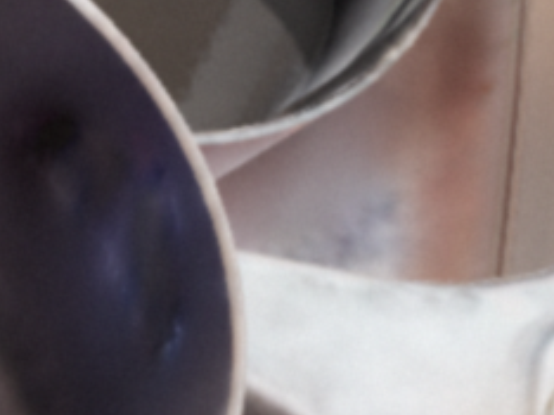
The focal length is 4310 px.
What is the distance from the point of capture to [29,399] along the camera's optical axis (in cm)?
83.5

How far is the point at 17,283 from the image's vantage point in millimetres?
834

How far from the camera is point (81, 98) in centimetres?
79.5

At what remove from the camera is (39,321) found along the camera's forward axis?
832 millimetres

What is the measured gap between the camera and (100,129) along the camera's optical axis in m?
0.795

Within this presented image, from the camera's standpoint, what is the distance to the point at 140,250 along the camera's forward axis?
79.4 cm

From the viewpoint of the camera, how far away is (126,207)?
795mm

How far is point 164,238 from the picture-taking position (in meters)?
0.785

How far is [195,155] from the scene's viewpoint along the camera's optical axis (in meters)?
0.772

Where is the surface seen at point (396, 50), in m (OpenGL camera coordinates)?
(0.031, 0.041, -1.120)
